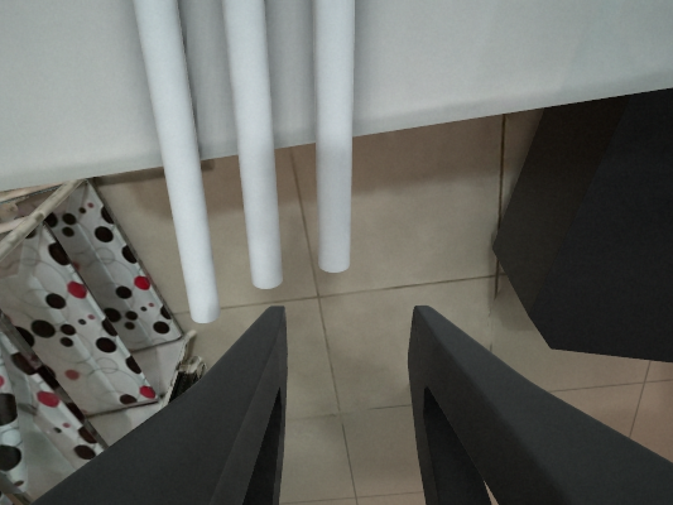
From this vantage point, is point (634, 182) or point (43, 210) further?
point (43, 210)

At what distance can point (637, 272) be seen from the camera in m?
0.770

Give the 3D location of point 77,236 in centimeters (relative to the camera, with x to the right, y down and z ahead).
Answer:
(-49.9, -3.0, 95.6)

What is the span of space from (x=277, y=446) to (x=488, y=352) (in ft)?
0.118

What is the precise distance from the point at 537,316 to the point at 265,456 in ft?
2.649

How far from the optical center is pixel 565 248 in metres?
0.745

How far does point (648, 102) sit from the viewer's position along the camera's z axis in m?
0.635

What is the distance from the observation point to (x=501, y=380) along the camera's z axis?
0.196ft

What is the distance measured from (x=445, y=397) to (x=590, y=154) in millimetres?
728

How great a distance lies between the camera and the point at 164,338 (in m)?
1.106

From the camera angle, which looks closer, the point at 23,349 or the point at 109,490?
the point at 109,490

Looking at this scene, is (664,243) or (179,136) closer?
(179,136)

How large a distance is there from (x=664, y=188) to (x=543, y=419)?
30.73 inches

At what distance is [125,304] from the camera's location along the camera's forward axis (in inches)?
41.36

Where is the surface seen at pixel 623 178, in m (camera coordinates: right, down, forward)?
(0.384, -0.099, 0.688)

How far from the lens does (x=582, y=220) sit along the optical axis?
0.721 metres

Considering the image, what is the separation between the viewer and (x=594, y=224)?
28.52 inches

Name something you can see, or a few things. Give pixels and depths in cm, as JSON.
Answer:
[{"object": "white pole", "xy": [201, 285], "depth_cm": 16.8}]
